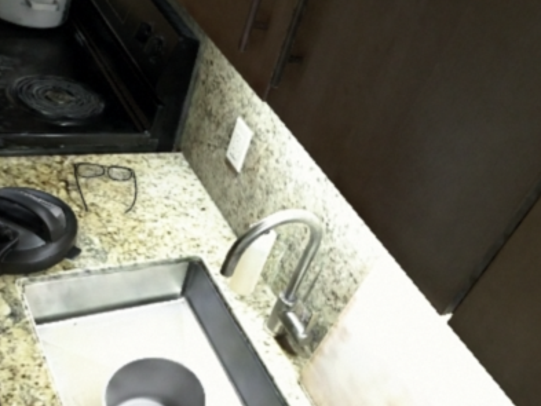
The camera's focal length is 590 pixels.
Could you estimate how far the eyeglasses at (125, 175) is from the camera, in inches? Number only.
61.4

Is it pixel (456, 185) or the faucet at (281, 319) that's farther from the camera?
faucet at (281, 319)

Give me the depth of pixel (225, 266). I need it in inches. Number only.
42.0

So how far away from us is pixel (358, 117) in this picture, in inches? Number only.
27.0

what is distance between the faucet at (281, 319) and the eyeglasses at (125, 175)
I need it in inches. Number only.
23.1

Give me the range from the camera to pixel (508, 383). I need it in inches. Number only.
20.9

